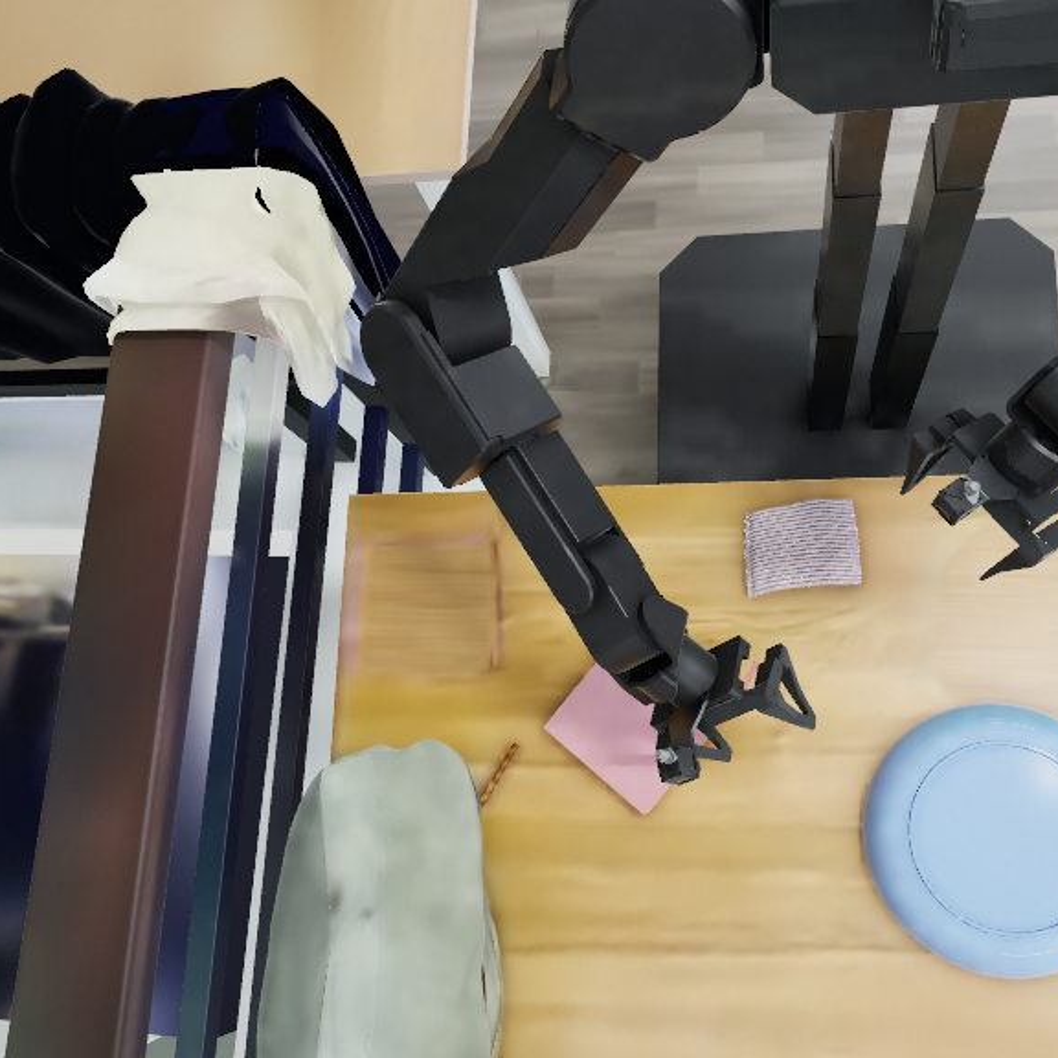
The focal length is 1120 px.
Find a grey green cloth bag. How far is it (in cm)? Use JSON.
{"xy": [346, 967], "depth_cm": 98.5}
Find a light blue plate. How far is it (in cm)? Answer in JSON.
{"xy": [981, 801], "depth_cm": 105.1}
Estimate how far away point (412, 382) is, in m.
0.960
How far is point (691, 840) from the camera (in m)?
1.126
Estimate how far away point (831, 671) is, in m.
1.141
